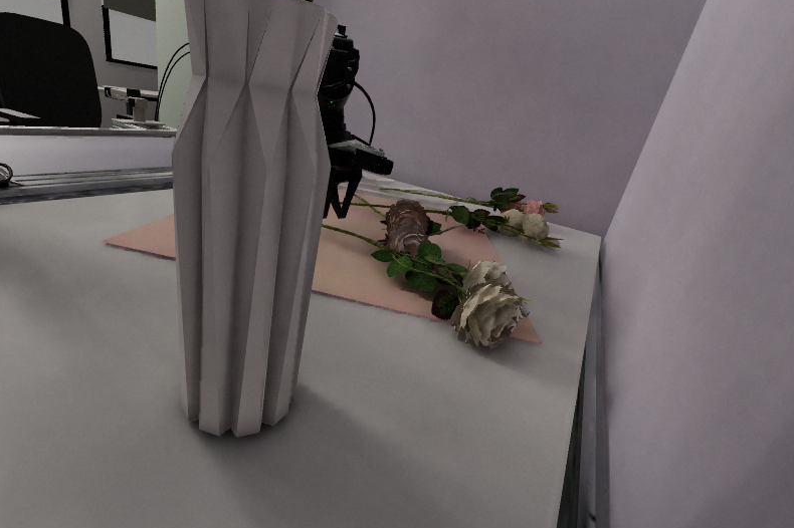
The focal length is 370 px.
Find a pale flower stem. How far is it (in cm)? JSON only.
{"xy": [405, 234], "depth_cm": 52.6}
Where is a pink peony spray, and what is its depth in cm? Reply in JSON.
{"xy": [507, 196], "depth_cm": 87.5}
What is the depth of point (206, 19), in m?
0.15
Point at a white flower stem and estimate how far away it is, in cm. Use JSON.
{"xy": [476, 319], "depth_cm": 35.1}
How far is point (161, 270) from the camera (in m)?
0.41
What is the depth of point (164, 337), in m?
0.31
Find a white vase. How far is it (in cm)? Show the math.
Position in the image: (231, 226)
Opposite edges: (173, 205), (323, 212)
Span in pixels = sqrt((323 - 173)^2 + (212 - 205)^2) = 150 px
Physical span: about 7.8 cm
Distance from the camera = focal length * physical span / span in pixels = 370 * 7.8 / 150 = 19.2 cm
